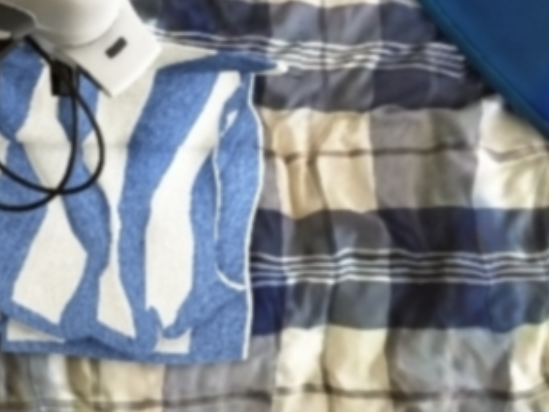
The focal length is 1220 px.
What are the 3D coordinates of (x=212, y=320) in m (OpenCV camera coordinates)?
(-0.073, 0.135, 1.442)

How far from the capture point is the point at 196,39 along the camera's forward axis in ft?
5.18

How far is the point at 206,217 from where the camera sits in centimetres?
146.0

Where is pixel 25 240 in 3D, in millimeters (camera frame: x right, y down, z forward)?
(-288, 41, 1400)

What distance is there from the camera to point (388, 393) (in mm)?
1501

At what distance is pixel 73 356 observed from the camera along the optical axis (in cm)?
142.1

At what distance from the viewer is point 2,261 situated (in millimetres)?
1390

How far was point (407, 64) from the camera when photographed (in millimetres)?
1632

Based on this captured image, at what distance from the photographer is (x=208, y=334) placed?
144.0 centimetres

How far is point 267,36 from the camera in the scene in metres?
1.59

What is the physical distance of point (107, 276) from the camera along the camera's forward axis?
141.2 cm

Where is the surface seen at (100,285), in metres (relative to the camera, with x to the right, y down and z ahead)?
(-0.202, 0.092, 1.409)
